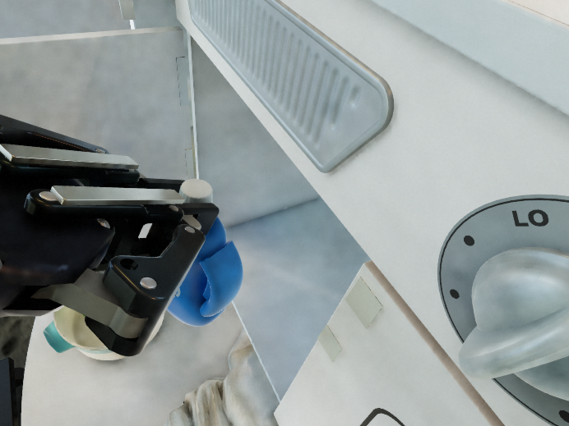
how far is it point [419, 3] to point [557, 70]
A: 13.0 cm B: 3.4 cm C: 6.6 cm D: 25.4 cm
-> B
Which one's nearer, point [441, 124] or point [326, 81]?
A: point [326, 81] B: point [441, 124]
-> B
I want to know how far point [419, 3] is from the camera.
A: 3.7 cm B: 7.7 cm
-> B
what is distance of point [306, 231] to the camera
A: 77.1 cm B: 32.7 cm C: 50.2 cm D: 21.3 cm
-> C
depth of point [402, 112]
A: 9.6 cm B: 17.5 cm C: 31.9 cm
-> A
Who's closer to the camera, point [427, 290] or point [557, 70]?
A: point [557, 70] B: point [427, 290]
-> A
